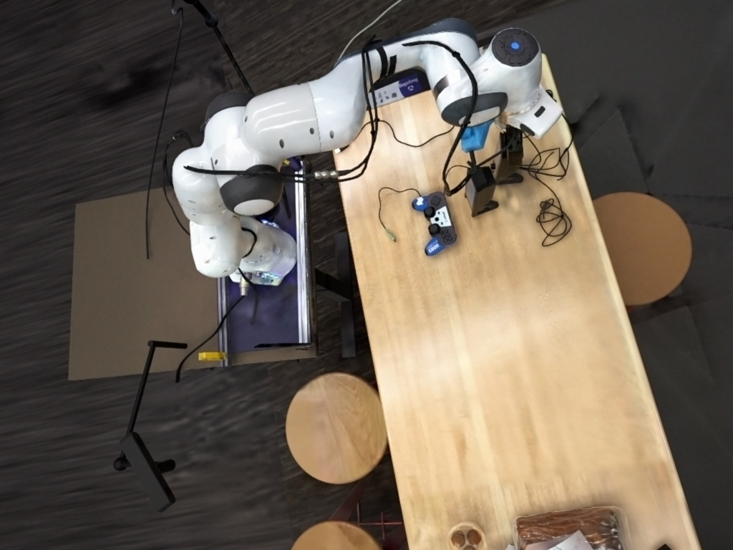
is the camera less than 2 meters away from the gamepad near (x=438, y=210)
yes
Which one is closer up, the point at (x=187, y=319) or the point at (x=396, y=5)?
point at (x=187, y=319)
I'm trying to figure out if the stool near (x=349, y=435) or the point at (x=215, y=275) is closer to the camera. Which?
point at (x=215, y=275)
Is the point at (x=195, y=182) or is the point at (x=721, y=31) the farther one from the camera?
point at (x=721, y=31)
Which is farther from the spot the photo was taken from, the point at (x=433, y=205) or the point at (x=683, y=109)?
point at (x=683, y=109)
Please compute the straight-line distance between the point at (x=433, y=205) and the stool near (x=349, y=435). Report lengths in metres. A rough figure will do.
0.8
